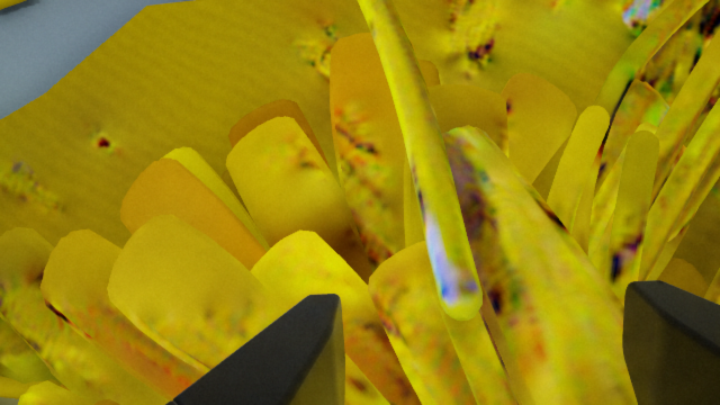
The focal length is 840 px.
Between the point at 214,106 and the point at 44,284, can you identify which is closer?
the point at 44,284

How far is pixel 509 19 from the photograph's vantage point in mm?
310

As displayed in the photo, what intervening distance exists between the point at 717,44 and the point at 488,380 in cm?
10.6

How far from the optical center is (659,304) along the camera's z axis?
9.4cm

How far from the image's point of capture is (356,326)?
19.7 centimetres

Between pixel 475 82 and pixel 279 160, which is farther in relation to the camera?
pixel 475 82

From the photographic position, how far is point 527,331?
0.502 ft

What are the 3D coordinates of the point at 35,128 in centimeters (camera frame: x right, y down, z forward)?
(-11.8, -2.7, 30.7)

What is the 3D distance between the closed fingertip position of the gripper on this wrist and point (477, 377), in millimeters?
47

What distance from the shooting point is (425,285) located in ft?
0.555

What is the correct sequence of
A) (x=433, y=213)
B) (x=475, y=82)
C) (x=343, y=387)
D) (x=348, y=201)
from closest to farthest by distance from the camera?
(x=343, y=387)
(x=433, y=213)
(x=348, y=201)
(x=475, y=82)

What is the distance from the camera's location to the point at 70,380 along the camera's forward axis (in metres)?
0.224

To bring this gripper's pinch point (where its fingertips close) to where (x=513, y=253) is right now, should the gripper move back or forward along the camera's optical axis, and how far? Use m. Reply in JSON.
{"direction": "forward", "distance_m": 0.053}

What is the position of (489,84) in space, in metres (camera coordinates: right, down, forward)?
(0.047, -0.042, 0.304)

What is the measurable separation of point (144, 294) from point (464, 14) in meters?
0.177

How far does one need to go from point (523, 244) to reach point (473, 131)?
0.102 feet

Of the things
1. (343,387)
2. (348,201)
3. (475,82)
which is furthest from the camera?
(475,82)

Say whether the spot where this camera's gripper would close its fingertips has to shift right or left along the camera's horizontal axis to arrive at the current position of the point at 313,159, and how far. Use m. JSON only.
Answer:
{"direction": "left", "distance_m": 0.029}

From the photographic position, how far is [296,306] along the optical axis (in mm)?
100

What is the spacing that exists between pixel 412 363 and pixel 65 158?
0.184m

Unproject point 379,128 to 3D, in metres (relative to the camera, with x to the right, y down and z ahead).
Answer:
(0.006, -0.021, 0.246)

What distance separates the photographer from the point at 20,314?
0.229 meters

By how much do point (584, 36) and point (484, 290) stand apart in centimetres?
17.5

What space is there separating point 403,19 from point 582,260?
17.1 cm

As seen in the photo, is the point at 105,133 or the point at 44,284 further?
the point at 105,133

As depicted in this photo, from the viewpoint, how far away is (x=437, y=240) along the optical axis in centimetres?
13.5

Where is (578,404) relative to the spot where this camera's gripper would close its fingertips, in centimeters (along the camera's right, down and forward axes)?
(2.2, 1.8, 3.6)
